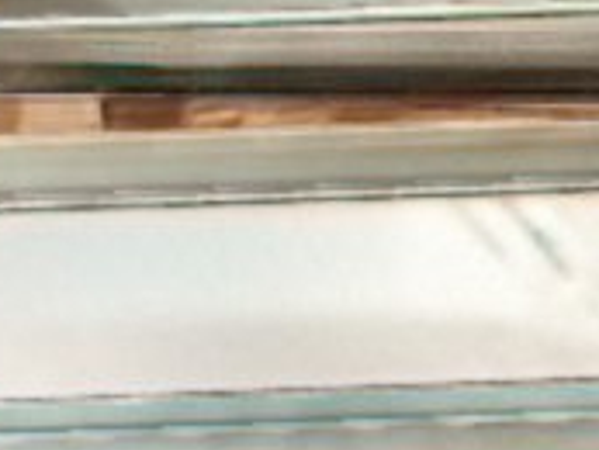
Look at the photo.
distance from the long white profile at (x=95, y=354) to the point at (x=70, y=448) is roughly 3 cm
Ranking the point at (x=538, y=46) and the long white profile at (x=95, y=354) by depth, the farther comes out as the point at (x=538, y=46).
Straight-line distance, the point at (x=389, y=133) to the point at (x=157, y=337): 8 cm.
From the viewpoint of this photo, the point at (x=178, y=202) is 29 cm away.
